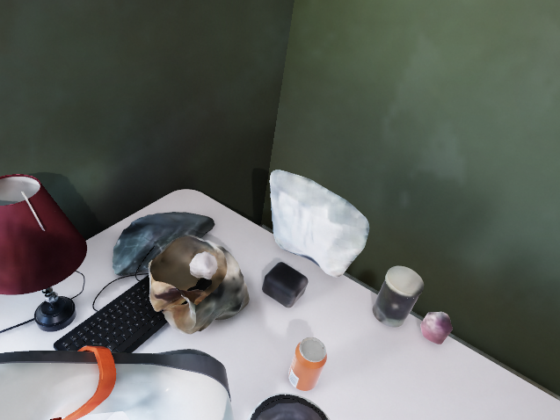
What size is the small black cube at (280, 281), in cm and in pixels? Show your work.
Real span: about 10.5 cm
Opposite edges: (267, 273), (301, 295)
Apparent span = sqrt((301 - 267)^2 + (295 - 273)^2) = 40 px
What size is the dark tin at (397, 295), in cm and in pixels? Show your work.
Real span: about 15.8 cm
Opposite edges: (383, 324), (411, 269)
Apparent span = sqrt((411 - 383)^2 + (324 - 269)^2) = 62 px
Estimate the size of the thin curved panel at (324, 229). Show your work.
Real span: about 28.1 cm
Opposite edges: (270, 200), (362, 250)
Apparent span = sqrt((362 - 270)^2 + (250 - 200)^2) = 105 px
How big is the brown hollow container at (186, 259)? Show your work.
Real span: about 22.2 cm
Opposite edges: (151, 302), (237, 262)
Apparent span = sqrt((237 - 151)^2 + (302 - 262)^2) = 95 px
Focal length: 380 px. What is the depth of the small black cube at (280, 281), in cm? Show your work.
Depth = focal length * real span / apparent span = 380 * 10.5 / 40 = 99.8 cm
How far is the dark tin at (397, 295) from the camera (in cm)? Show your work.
Depth = focal length * real span / apparent span = 380 * 15.8 / 62 = 96.8 cm
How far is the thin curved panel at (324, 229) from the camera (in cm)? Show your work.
Depth = focal length * real span / apparent span = 380 * 28.1 / 105 = 101.7 cm
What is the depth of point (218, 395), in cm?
36.6
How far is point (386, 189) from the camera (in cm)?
161.0
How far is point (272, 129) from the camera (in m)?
1.802
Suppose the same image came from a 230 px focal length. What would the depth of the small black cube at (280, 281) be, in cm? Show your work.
Depth = focal length * real span / apparent span = 230 * 10.5 / 40 = 60.4 cm
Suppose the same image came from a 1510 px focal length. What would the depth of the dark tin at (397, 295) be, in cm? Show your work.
Depth = focal length * real span / apparent span = 1510 * 15.8 / 62 = 384.8 cm
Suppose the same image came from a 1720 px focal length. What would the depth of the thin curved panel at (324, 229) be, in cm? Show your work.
Depth = focal length * real span / apparent span = 1720 * 28.1 / 105 = 460.3 cm
